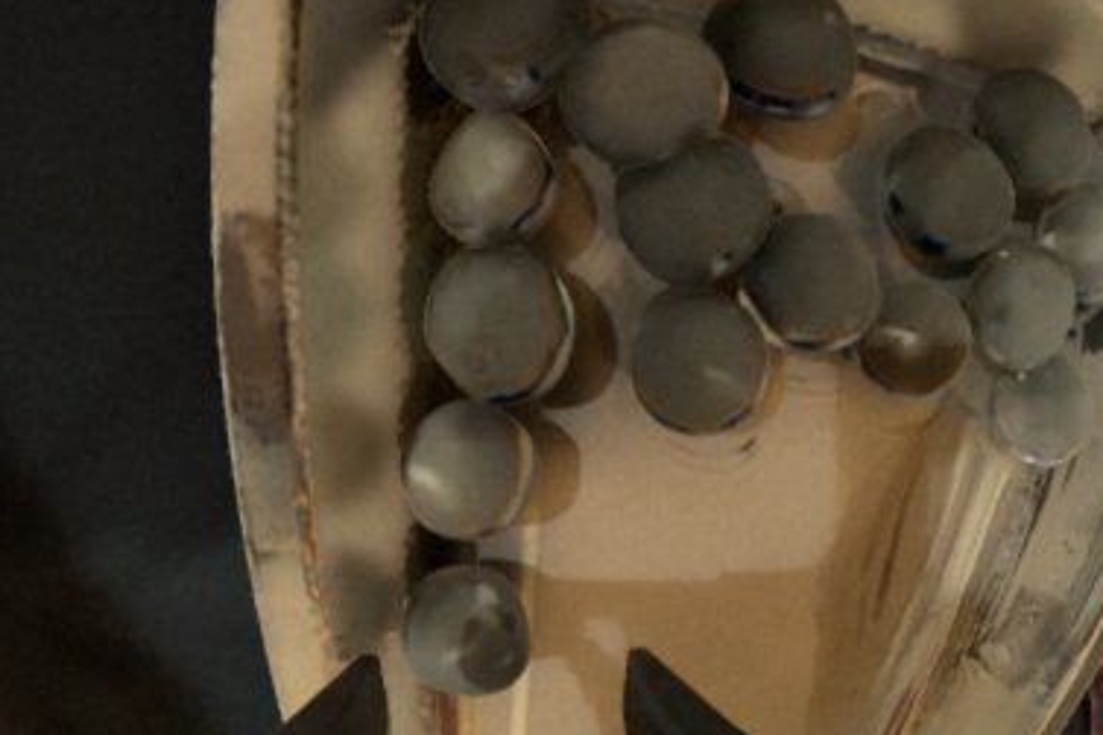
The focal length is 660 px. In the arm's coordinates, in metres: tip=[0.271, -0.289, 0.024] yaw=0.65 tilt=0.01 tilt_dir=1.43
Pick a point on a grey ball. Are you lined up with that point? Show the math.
Grey ball: pixel (460, 639)
Spot straight below the gripper: (502, 527)
Error right in the picture ≈ -0.009 m
Error up in the picture ≈ -0.011 m
Picture right, in the arm's axes = (cos(yaw), sin(yaw)) = (cos(0.65), sin(0.65)) = (0.796, 0.605)
Picture up, in the arm's axes = (-sin(yaw), cos(yaw)) = (-0.605, 0.796)
Move = error right × picture right + error up × picture up = -0.009 × (0.796, 0.605) + (-0.011) × (-0.605, 0.796) = (-0.001, -0.014) m
Goal = tip + move = (0.271, -0.289) + (-0.001, -0.014) = (0.270, -0.303) m
Distance to move = √((-0.001)² + (-0.014)²) = 0.014 m
Lined up (within 0.02 m)? 0.014 < 0.02, so yes
